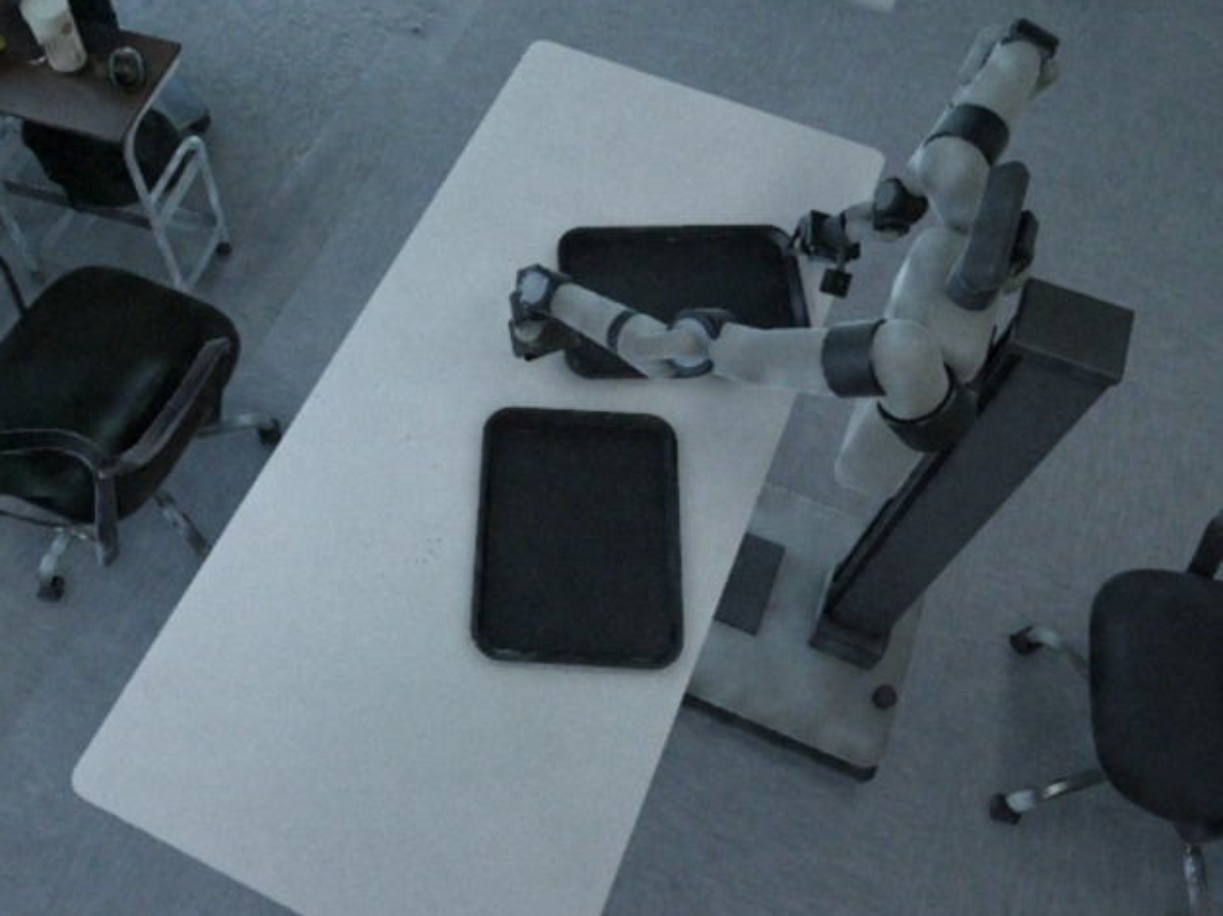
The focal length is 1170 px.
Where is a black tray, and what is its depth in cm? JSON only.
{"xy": [604, 559], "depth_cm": 176.5}
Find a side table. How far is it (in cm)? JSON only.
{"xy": [189, 245], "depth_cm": 290.3}
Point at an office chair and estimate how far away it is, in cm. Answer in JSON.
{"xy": [96, 458], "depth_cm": 193.8}
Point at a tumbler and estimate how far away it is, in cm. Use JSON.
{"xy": [49, 6], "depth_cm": 225.8}
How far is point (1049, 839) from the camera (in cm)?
225.2
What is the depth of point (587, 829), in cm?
156.7
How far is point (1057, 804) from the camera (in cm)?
228.5
